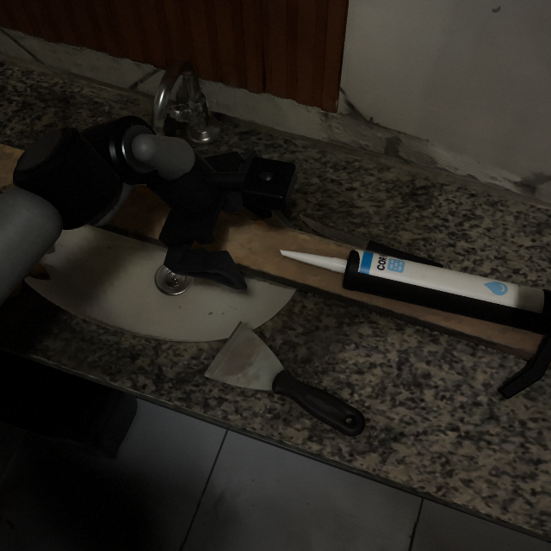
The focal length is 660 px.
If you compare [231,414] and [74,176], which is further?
[231,414]

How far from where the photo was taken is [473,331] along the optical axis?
781 mm

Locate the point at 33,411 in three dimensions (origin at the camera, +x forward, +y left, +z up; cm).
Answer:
(156.4, 57.7, -32.5)

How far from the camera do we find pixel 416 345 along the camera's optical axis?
31.38 inches

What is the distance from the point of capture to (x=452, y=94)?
2.559 feet

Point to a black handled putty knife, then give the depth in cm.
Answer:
(247, 360), 78.3 cm

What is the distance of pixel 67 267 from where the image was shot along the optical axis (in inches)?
39.26

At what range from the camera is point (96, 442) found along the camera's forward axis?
1.377 meters

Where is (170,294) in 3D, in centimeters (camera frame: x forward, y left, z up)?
(102.3, 16.4, -2.9)

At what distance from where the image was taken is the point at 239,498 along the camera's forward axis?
1582 mm

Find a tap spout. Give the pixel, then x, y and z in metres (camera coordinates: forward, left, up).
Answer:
[167,88], at (0.771, 0.127, 0.220)

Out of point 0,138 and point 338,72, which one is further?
point 0,138

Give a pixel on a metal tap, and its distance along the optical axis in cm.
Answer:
(209, 125), 93.8 cm

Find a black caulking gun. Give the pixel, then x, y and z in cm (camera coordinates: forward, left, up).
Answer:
[540, 367], at (74.9, -30.2, -10.5)

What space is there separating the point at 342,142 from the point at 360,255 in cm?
21.9

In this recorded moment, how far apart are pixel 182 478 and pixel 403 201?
1012 mm

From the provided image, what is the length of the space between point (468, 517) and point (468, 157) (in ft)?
3.362

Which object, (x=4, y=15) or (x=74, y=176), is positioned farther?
(x=4, y=15)

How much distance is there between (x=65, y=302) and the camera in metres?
0.949

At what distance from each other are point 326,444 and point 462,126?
423mm

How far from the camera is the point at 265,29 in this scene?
788 mm

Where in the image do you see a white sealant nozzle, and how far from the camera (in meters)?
[331, 262], 0.788 meters
